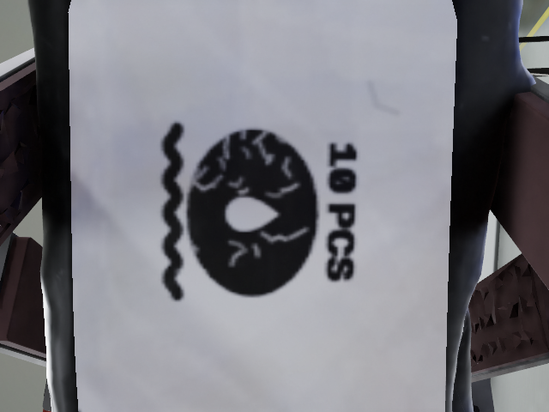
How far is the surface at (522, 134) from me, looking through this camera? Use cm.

7.5 cm

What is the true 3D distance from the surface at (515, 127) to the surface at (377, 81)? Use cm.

2.4 cm

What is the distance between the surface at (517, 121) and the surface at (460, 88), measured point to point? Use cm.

1.2 cm

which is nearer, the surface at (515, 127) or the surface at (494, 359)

the surface at (515, 127)

